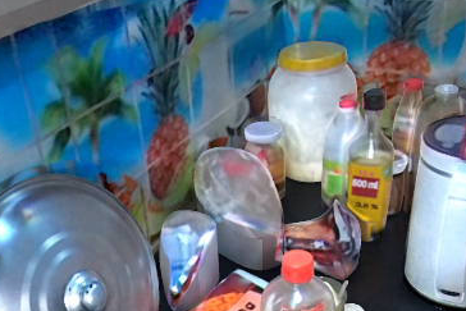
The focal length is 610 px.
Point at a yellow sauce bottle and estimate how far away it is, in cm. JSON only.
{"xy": [378, 149], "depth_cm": 101.6}
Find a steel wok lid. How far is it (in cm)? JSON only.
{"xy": [36, 274], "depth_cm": 76.3}
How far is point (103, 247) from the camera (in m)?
0.838
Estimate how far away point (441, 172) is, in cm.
84.7
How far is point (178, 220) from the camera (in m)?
1.024
